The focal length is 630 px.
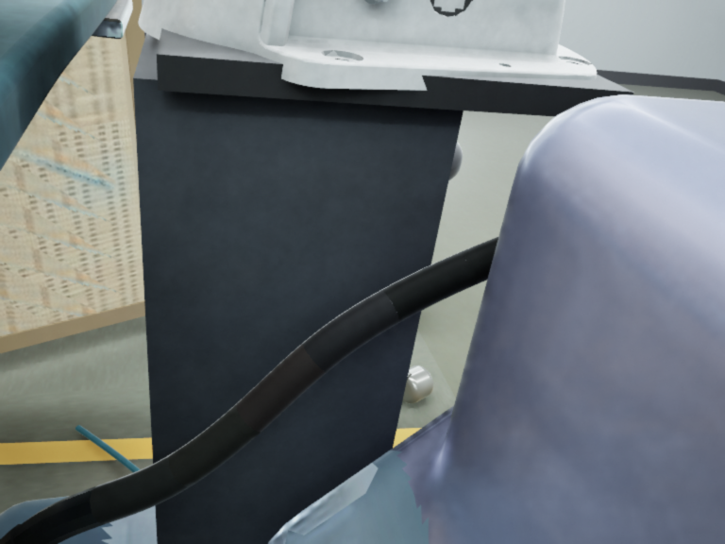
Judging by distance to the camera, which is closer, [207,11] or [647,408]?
[647,408]

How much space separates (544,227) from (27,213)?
41.73 inches

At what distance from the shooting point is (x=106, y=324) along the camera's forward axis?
1.234m

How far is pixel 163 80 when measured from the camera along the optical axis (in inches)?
9.26

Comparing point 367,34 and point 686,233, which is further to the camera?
point 367,34

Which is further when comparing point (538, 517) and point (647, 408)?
point (538, 517)

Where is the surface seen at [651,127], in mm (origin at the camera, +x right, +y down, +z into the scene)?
(74, -37, 163)

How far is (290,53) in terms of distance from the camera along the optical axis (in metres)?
0.241

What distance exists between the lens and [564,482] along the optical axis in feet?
0.562

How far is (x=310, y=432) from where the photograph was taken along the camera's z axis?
14.43 inches

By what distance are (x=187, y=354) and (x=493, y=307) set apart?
0.573ft

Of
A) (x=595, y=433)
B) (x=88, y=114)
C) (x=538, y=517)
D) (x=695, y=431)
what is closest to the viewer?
(x=695, y=431)

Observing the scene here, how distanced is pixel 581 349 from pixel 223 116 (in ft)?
0.568

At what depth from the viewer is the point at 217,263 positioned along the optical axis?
29.7cm

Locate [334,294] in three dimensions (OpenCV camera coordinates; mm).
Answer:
(-14, 11, 320)

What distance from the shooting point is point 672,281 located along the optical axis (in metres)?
0.134

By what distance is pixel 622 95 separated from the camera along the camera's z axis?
7.36 inches

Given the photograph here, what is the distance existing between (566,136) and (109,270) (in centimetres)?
114.0

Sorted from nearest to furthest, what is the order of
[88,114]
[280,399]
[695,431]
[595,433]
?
[695,431], [595,433], [280,399], [88,114]

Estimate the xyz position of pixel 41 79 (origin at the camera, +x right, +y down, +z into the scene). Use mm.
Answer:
(-140, -84, 276)

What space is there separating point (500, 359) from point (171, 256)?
16.1 cm

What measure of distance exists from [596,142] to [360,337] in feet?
0.398

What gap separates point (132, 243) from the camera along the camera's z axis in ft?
3.900
